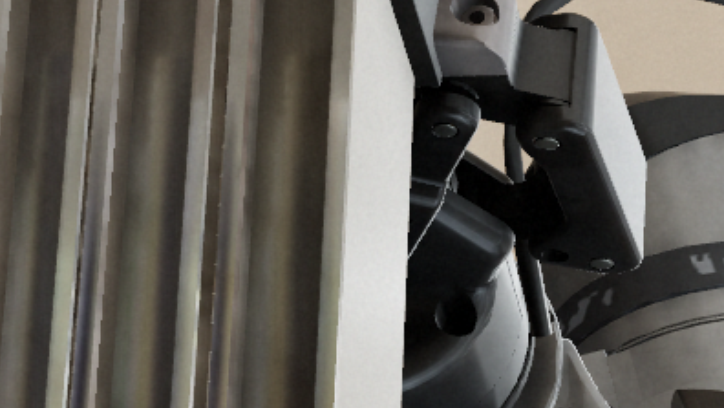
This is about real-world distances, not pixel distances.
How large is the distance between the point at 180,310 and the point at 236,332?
1.1 cm

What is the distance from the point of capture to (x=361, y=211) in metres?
0.196

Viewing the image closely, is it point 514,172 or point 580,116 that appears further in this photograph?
point 514,172

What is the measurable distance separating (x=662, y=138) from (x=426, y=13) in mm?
244

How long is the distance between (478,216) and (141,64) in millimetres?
93

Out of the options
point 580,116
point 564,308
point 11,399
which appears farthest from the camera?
point 564,308

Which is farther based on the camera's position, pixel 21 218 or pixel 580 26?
pixel 580 26

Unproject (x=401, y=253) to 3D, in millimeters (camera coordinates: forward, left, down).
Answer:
(222, -7, 9)

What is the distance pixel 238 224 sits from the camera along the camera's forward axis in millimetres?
192

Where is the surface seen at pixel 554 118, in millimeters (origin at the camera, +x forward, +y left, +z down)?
(232, -35, -16)

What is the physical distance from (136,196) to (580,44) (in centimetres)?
8.9

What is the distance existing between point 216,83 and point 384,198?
0.034 metres

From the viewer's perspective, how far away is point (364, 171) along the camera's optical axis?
198 mm

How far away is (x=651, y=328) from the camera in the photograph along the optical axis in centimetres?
41.3

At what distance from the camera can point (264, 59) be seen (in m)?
0.208

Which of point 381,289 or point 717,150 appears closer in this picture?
point 381,289

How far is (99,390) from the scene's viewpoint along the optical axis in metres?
0.202

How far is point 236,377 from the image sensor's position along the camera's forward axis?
198 mm

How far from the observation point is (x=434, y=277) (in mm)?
296

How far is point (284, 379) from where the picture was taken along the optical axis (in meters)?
0.198

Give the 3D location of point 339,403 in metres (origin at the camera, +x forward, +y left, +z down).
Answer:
(0.184, 0.003, 0.029)

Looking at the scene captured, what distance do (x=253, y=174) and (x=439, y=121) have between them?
4.5 centimetres

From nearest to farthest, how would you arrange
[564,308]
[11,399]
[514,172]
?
[11,399] → [514,172] → [564,308]
